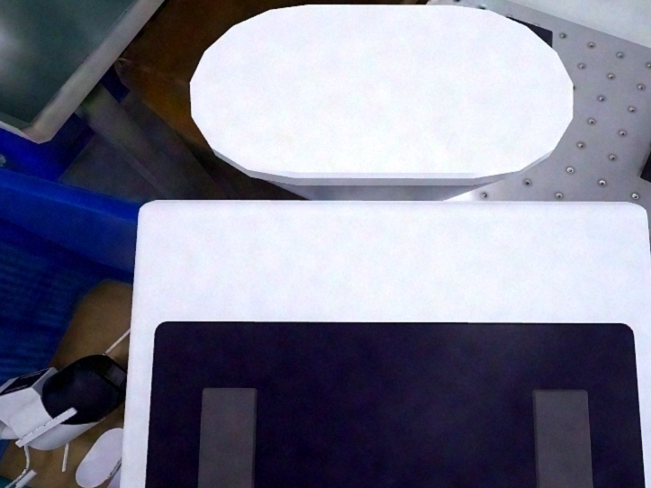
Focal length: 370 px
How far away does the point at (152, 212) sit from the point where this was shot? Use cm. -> 6.6 centimetres.
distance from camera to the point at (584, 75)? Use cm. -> 30.2 centimetres.
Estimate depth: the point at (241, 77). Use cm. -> 10.4 centimetres.
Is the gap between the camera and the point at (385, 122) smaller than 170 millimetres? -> Yes.
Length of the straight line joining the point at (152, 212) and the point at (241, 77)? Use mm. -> 54 millimetres.
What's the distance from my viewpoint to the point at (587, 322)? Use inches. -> 2.2 inches.
